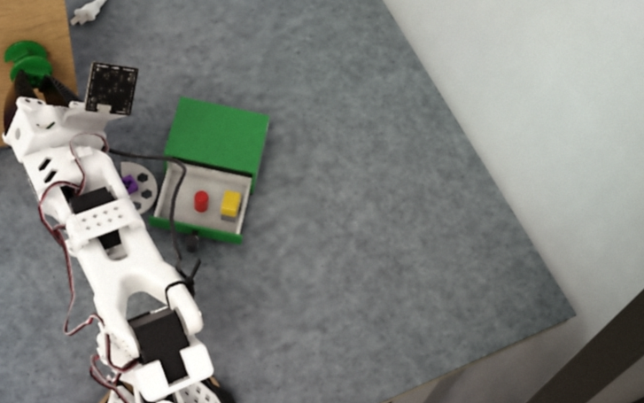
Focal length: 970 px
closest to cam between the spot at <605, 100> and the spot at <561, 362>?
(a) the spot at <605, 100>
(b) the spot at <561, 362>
a
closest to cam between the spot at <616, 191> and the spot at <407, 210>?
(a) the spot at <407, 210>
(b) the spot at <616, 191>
b
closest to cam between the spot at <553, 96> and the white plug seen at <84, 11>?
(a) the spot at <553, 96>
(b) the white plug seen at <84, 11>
a
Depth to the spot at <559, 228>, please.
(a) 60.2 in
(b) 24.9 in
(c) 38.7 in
c
